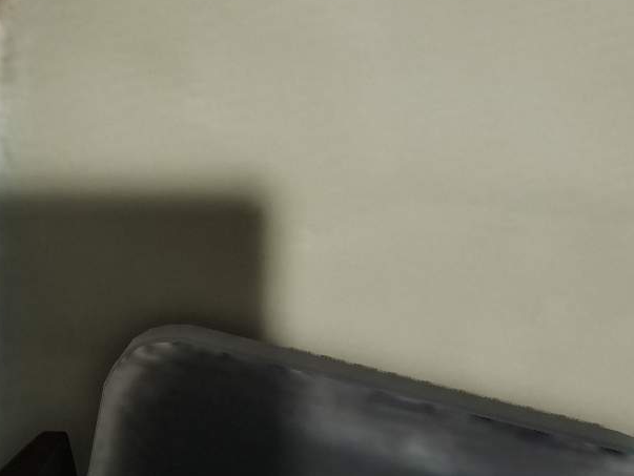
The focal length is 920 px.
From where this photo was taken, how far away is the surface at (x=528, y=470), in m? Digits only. 0.109
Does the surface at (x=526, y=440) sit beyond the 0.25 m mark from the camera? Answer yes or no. no
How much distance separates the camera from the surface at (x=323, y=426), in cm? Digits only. 10.8
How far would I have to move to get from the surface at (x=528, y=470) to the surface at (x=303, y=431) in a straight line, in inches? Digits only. 1.1
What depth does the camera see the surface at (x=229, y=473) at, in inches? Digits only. 4.3
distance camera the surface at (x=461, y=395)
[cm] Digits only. 11.3
